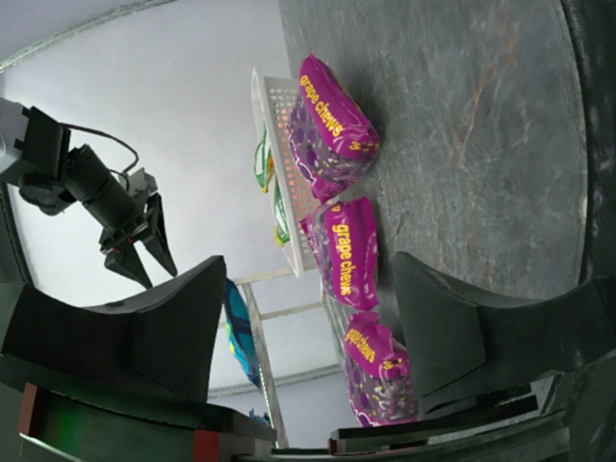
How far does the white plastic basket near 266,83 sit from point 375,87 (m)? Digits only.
0.220
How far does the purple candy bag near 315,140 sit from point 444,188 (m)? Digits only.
0.161
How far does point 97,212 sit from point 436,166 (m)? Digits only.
0.376
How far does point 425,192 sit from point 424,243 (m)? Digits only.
0.047
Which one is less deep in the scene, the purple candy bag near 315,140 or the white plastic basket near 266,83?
purple candy bag
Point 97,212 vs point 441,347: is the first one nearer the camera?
no
